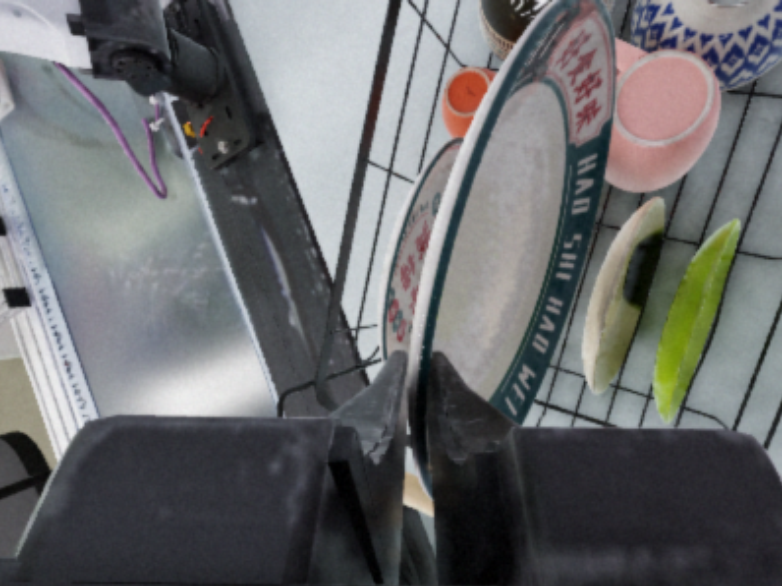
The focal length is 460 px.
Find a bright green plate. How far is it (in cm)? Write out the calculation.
Position in the image: (670, 390)
Edges: (658, 412), (720, 228)
Size in the image = sqrt((720 - 658)^2 + (412 - 228)^2) = 194 px
True size ≈ 12.7 cm
Distance from the camera = focal length * true size / size in the image = 460 * 12.7 / 194 = 30.1 cm
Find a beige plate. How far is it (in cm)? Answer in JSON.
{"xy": [606, 337], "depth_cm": 38.4}
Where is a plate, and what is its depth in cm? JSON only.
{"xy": [541, 122], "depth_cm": 19.3}
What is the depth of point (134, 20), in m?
0.40
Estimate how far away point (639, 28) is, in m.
0.35
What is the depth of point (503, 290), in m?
0.22
